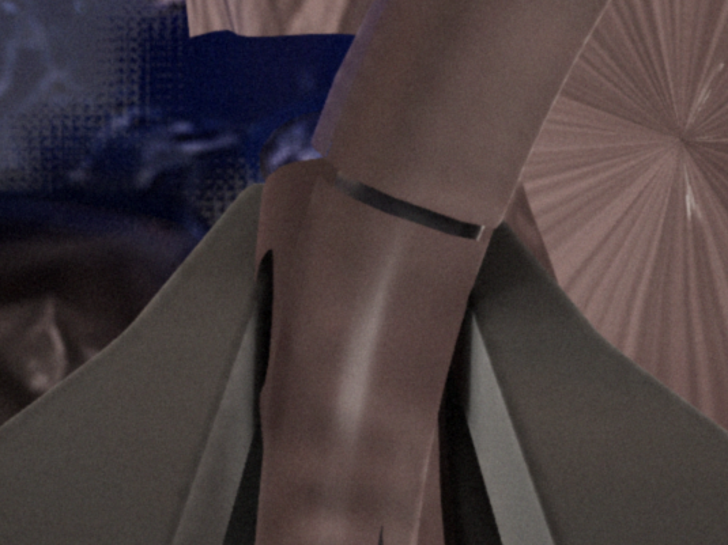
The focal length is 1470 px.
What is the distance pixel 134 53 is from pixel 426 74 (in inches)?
11.47

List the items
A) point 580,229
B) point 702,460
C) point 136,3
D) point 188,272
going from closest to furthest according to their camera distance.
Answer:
1. point 702,460
2. point 188,272
3. point 580,229
4. point 136,3

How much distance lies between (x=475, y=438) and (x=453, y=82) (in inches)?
0.93

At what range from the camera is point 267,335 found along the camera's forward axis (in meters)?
0.10

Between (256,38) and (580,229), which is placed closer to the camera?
(580,229)

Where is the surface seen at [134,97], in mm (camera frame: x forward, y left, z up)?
(371, 58, 44)

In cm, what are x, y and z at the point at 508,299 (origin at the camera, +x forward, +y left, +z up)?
(9.5, -0.9, -0.2)

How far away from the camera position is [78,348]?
33.6 centimetres

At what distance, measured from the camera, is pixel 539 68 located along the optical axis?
8.8cm

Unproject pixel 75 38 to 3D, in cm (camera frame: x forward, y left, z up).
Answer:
(36.7, 7.2, 5.9)

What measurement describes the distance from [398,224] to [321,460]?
0.052 ft

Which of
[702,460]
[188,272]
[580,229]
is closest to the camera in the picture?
[702,460]

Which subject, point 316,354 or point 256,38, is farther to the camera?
point 256,38

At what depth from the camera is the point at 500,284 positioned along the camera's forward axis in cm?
9.8

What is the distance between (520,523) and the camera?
0.08 metres

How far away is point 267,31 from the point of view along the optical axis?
21.2 centimetres

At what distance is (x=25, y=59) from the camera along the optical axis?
0.37 meters

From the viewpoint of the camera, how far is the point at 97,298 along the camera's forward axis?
0.34m

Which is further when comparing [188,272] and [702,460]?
[188,272]

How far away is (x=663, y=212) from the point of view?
345mm

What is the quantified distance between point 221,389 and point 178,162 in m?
0.30

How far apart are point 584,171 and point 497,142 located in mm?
257
